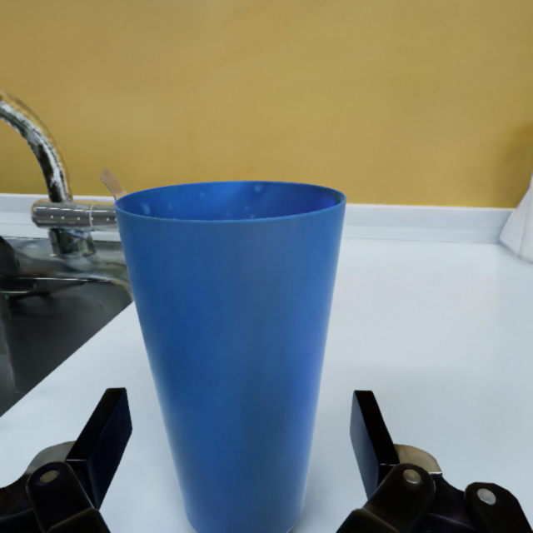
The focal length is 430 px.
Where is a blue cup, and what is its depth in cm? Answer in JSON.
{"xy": [244, 376], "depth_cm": 14.8}
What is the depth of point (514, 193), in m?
0.631
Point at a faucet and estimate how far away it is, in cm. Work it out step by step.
Location: (75, 222)
Opposite edges: (10, 93), (95, 253)
Span in pixels = sqrt((95 - 10)^2 + (253 - 93)^2) = 181 px
Actual span ≈ 23.2 cm
Depth = focal length * actual span / span in pixels = 430 * 23.2 / 181 = 55.1 cm
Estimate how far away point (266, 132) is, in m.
0.663
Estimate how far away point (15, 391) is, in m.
0.612
